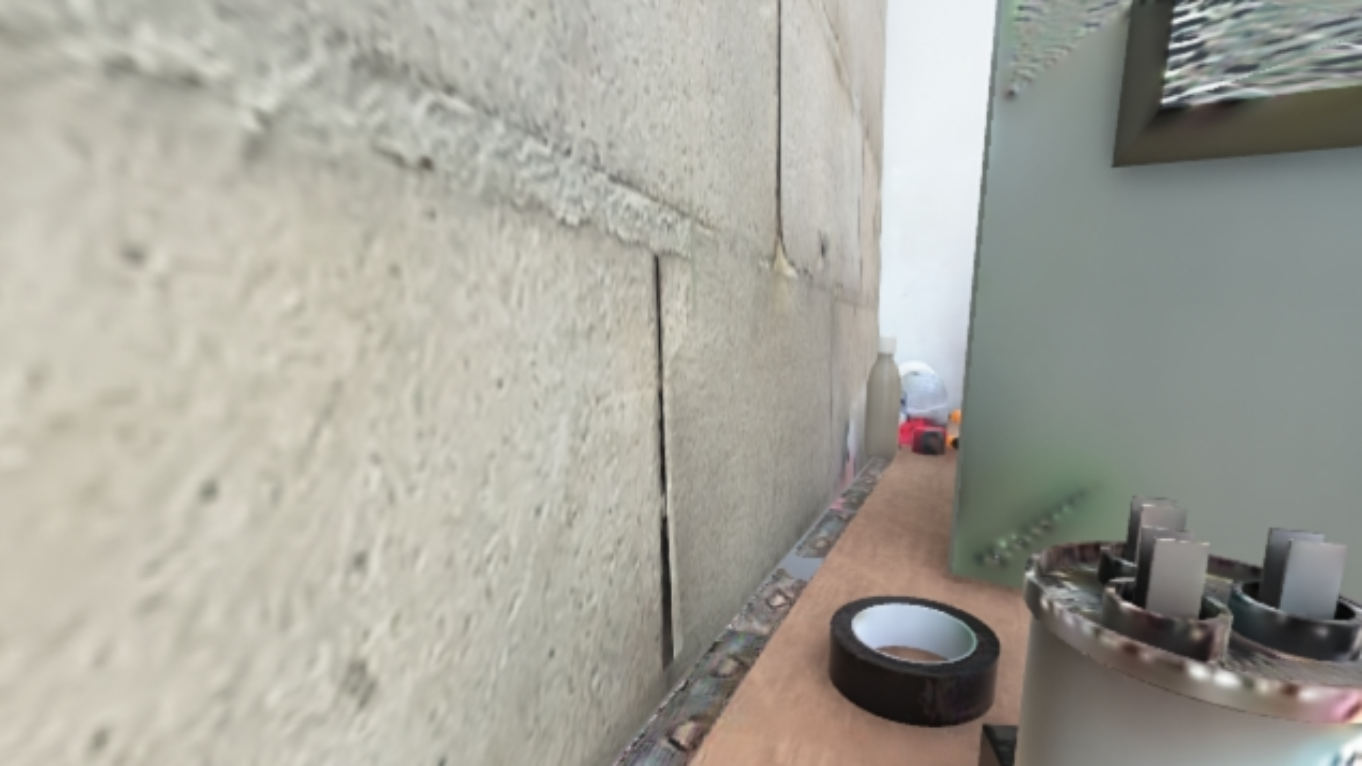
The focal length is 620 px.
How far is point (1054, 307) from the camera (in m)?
0.281
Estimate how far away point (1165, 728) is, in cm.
7.4
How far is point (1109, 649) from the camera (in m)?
0.077
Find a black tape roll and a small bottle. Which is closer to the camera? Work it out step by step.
Black tape roll: pixel (974, 661), depth: about 20.7 cm
Small bottle: pixel (876, 445), depth: about 62.5 cm
Compare the depths: 20.7 < 62.5
Closer: black tape roll
